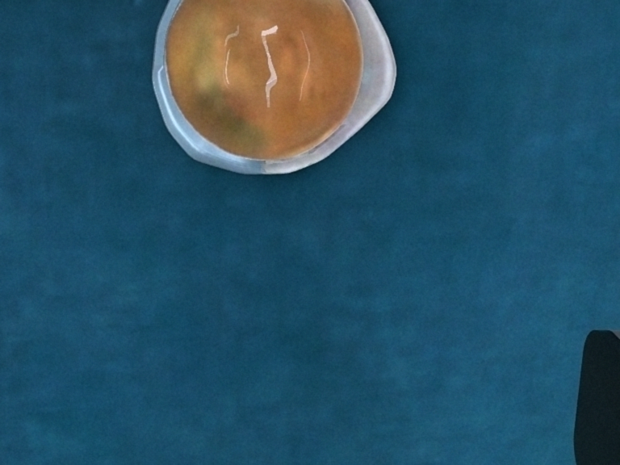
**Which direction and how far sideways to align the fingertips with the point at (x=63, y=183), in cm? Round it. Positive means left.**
+10

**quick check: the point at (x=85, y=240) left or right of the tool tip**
left

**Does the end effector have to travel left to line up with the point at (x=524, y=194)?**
no

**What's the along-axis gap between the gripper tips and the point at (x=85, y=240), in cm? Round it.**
21

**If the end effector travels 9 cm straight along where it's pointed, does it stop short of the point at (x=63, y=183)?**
yes

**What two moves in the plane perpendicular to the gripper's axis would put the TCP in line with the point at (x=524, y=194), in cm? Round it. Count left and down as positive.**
(-10, +2)

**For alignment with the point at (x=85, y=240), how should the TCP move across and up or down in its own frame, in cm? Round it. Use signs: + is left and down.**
(+9, +4)

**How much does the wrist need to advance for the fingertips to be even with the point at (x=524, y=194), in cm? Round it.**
21

